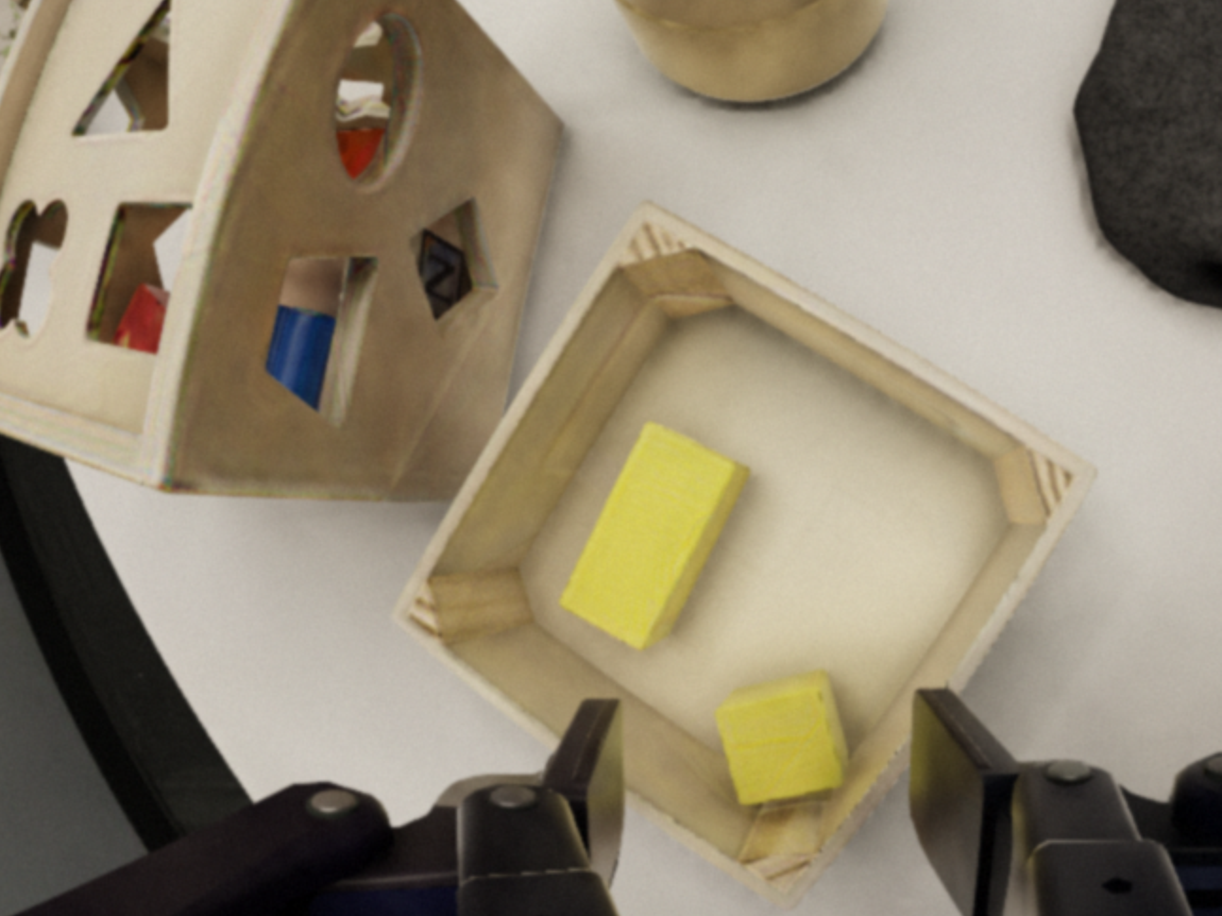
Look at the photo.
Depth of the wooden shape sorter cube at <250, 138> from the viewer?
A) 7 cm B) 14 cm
B
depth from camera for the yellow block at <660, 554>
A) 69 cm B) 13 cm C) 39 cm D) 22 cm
D
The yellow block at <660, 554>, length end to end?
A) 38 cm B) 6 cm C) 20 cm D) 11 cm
B
